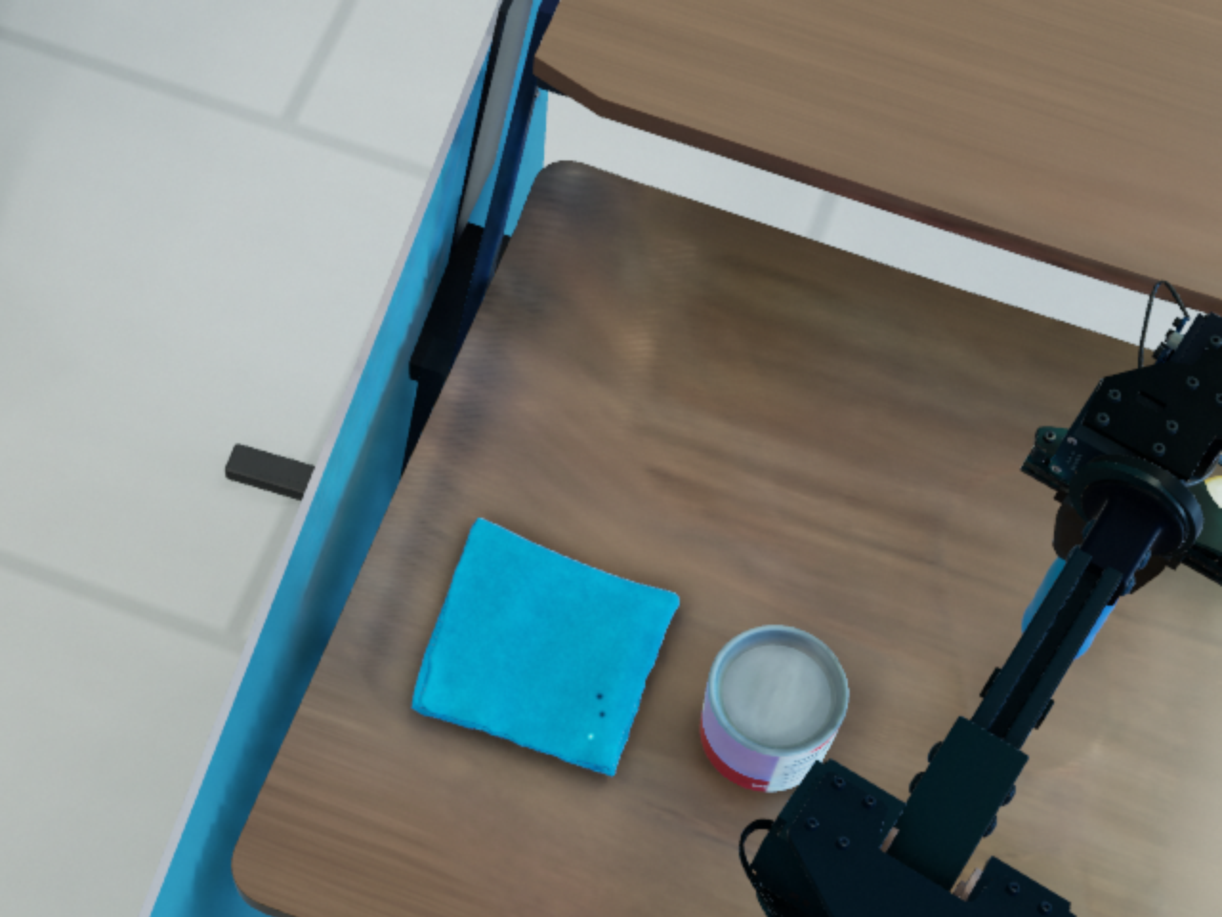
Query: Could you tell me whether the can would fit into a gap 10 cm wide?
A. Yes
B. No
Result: A
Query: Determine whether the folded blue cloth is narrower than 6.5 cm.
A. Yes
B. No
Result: B
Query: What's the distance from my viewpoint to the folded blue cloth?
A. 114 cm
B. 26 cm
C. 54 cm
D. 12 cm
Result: A
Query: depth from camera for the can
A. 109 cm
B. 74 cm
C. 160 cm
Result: A
